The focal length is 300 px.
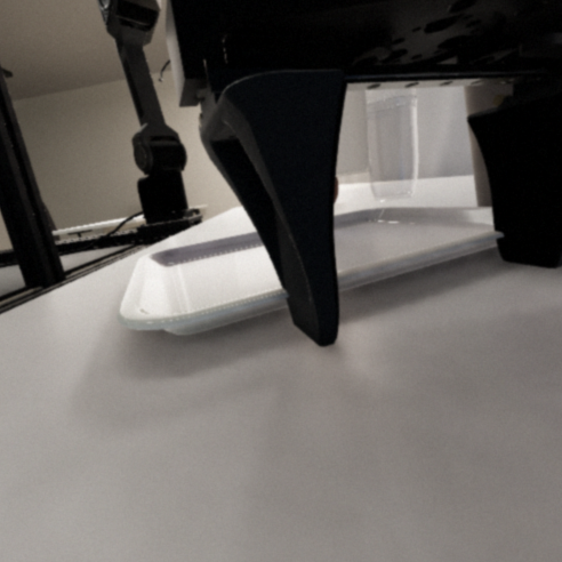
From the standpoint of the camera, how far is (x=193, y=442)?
0.065 meters

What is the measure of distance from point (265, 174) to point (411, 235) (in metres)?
0.174

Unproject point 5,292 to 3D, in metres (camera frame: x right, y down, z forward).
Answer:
(-0.312, 0.011, 0.321)

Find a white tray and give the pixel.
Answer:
(186, 306)

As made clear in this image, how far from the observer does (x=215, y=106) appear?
66 millimetres

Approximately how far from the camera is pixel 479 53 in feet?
0.329

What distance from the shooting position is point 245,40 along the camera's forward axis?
0.229 feet

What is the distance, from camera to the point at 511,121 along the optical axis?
0.411ft

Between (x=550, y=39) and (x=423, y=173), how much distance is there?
133.9 centimetres

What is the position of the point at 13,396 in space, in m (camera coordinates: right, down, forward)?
(-0.082, 0.035, 0.090)

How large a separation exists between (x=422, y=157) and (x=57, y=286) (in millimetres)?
1352

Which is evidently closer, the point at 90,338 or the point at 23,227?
the point at 90,338

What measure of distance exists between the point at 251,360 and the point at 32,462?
54mm

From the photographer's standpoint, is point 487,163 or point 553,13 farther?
point 487,163

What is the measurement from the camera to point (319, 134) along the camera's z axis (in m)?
0.063

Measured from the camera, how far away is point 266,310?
11.9cm

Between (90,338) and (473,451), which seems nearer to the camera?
(473,451)

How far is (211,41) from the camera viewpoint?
0.203 ft
